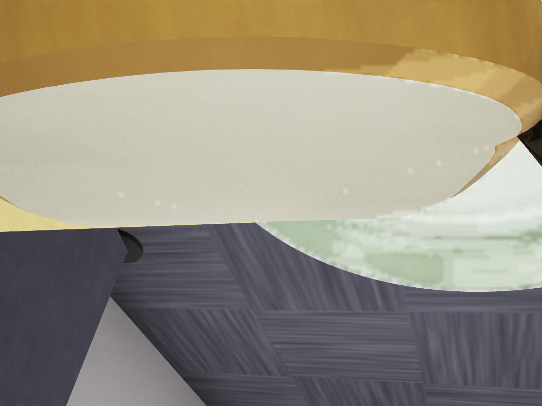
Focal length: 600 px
[request] If I'm looking through this camera, how far away is the surface at (73, 85)? Tell me briefly.
[reply] From where the picture was taken, the surface at (73, 85) is about 6.8 centimeters away.
[request] If I'm looking through this camera, how far away is the surface at (110, 11)? Tell me briefly.
[reply] From where the picture was taken, the surface at (110, 11) is about 6.2 centimeters away.
[request] If I'm looking through this camera, how far away is the surface at (153, 189)? Tell me briefly.
[reply] From where the picture was taken, the surface at (153, 189) is about 12.1 centimeters away.
